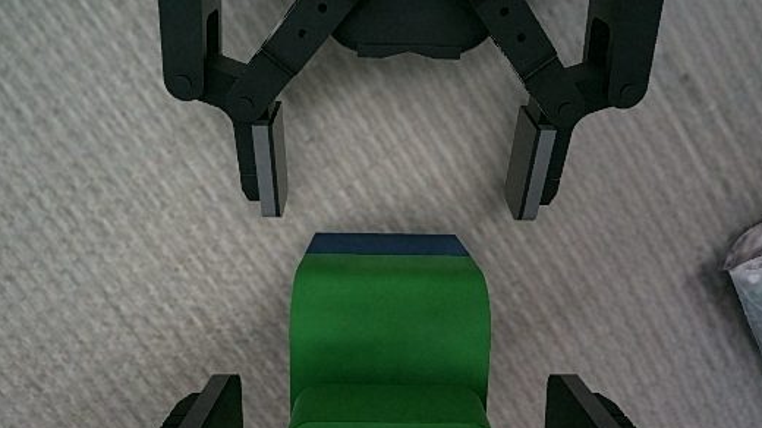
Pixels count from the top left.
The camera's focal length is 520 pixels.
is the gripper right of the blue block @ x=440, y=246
No

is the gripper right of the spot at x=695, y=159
No

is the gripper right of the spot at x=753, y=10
No

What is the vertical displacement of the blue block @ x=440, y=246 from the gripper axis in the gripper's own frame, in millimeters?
29 mm up

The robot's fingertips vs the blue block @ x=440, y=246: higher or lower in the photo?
Lower

